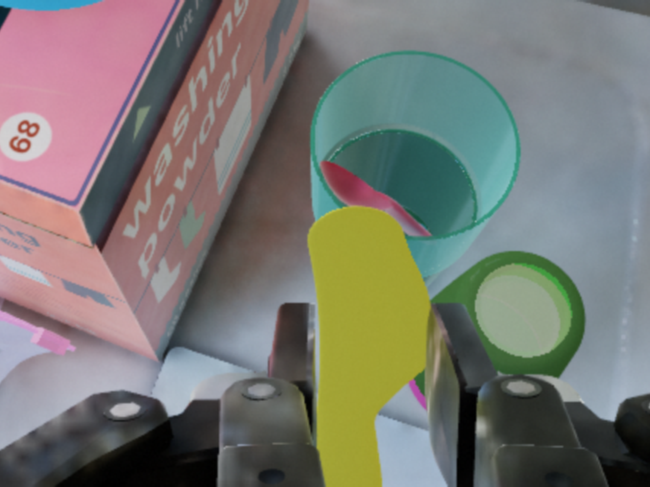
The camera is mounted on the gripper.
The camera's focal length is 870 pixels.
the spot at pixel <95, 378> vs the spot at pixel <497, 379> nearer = spot at pixel <497, 379>
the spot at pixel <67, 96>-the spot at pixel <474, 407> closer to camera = spot at pixel <474, 407>
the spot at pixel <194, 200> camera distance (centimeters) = 40.3
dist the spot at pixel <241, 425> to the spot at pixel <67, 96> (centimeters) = 18.2
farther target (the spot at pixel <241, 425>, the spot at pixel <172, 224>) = spot at pixel <172, 224>
